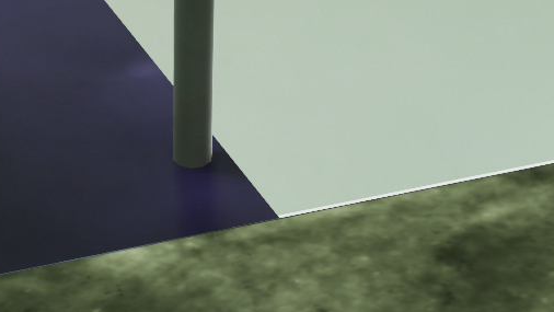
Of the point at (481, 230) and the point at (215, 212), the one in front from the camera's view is the point at (481, 230).
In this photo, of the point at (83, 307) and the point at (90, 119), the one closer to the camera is the point at (83, 307).
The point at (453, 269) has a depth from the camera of 438 mm.
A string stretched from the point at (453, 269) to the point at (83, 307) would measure 105 mm.
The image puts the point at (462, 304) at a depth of 425 mm.
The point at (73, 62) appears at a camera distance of 773 mm.
